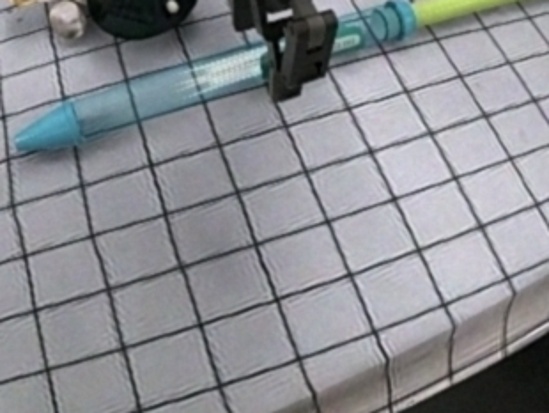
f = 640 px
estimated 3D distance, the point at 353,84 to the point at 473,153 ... 10.1 cm.
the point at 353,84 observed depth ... 46.0 cm.
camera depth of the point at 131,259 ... 39.2 cm.
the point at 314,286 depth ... 38.9 cm.
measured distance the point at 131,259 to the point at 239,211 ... 7.6 cm.
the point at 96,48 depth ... 46.8 cm.
